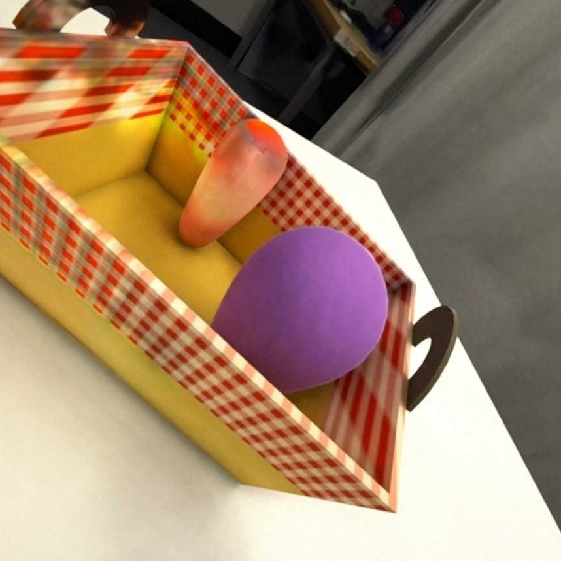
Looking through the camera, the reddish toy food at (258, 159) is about 228 mm away.
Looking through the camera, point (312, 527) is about 226 mm away.
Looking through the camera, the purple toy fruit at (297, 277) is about 161 mm away.
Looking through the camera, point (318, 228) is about 183 mm away.
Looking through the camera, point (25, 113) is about 183 mm away.
